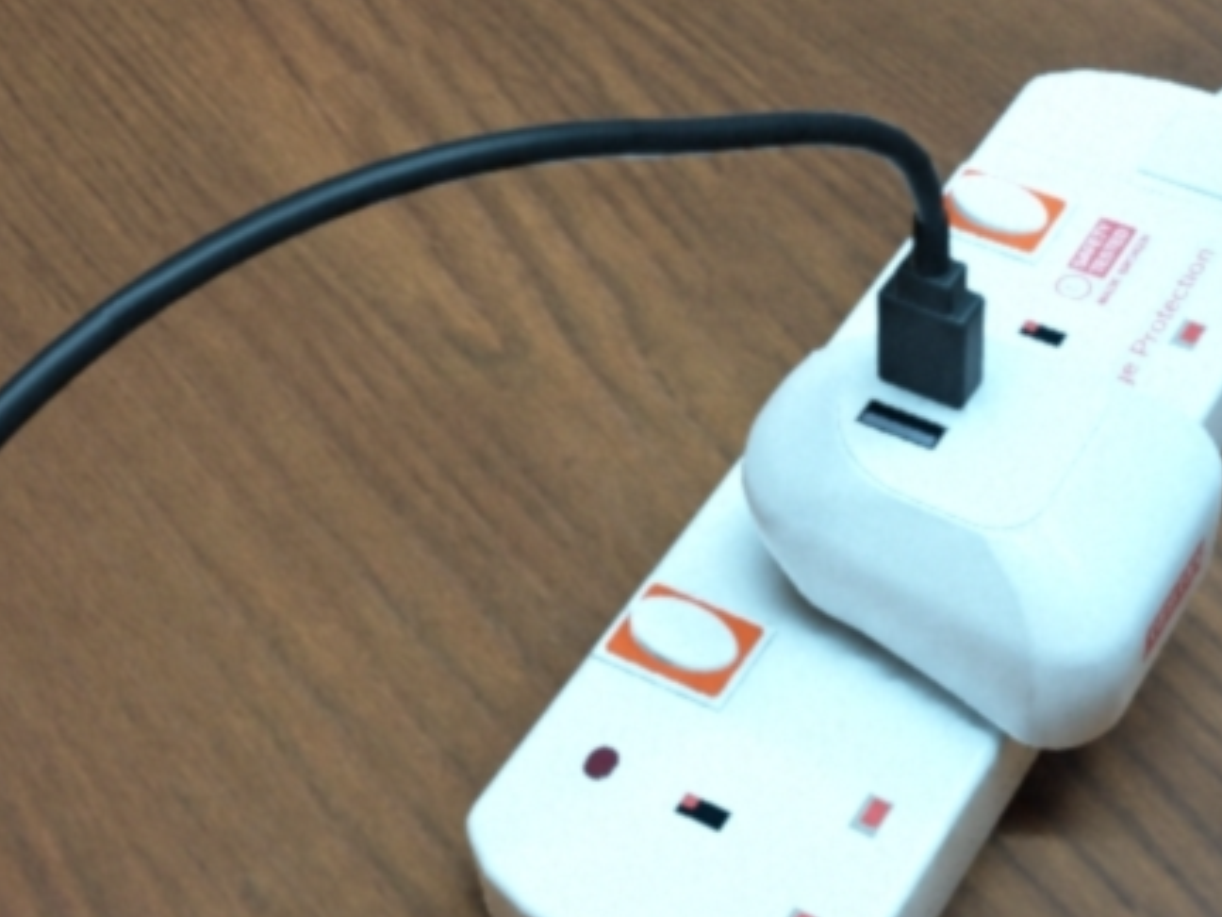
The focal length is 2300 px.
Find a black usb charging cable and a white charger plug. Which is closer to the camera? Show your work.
Black usb charging cable: at (589, 134), depth ≈ 25.0 cm
White charger plug: at (963, 519), depth ≈ 31.0 cm
Depths: 25.0 < 31.0
Closer: black usb charging cable
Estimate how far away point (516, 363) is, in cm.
41.7
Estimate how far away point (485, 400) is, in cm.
41.2
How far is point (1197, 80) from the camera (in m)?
0.46
